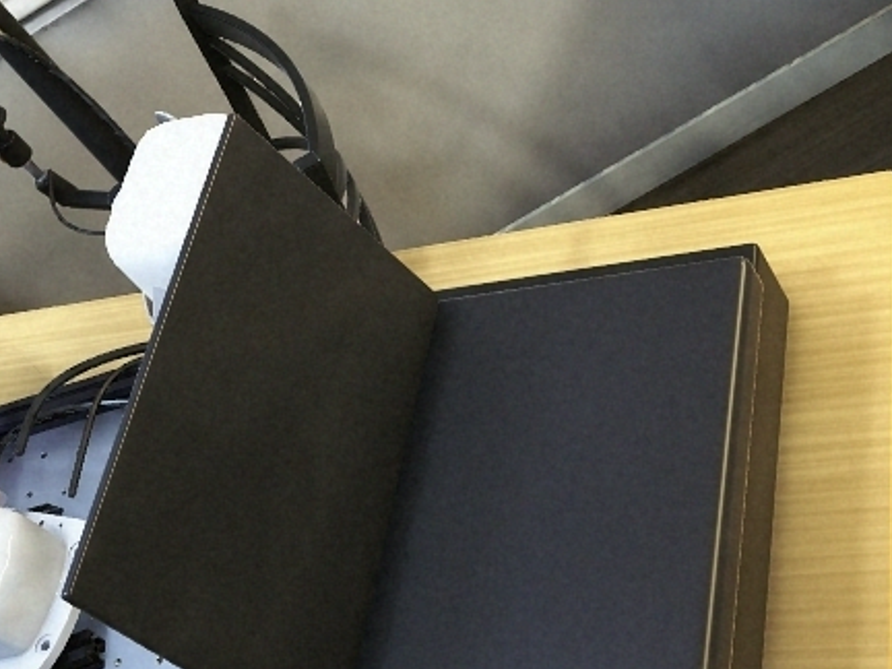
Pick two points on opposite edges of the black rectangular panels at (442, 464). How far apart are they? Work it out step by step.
Actual span ≈ 37.0 cm
Edge pixels: (136, 378), (741, 548)
Span in the image = √((741 − 136)² + (548 − 378)²) = 628 px
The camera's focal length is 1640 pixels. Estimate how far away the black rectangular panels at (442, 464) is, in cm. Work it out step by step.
Distance = focal length × actual span ÷ span in the image = 1640 × 37.0 ÷ 628 = 96.6 cm
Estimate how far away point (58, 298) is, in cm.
252.8
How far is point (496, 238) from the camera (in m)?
1.381
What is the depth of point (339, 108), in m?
2.436
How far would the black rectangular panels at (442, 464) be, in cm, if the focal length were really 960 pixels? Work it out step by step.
Distance = focal length × actual span ÷ span in the image = 960 × 37.0 ÷ 628 = 56.6 cm
